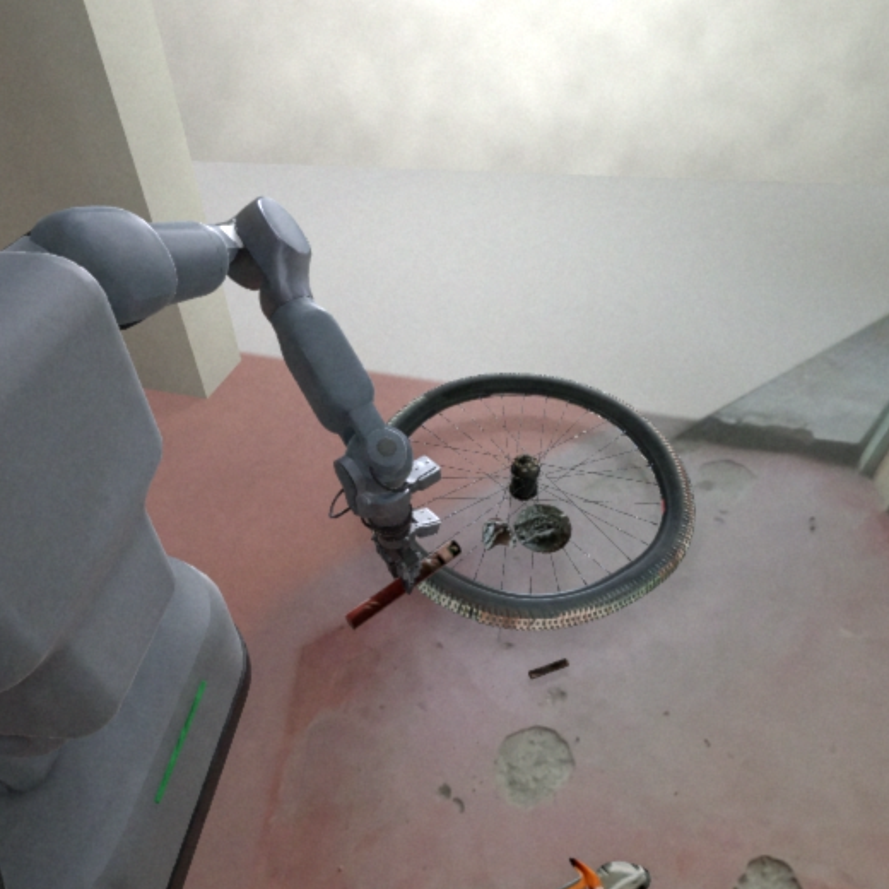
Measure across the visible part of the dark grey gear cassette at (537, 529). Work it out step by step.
Real size ≈ 18.4 cm
Edges: (482, 529), (572, 529)
Size in the image = 572 - 482 = 90 px
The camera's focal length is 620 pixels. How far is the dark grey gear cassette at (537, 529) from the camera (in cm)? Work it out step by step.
Distance = focal length × real size / size in the image = 620 × 18.4 / 90 = 126.8 cm
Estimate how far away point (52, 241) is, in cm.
53.6
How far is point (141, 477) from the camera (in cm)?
57.3
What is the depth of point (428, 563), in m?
1.086
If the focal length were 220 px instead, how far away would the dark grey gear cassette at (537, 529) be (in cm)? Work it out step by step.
Distance = focal length × real size / size in the image = 220 × 18.4 / 90 = 45.0 cm
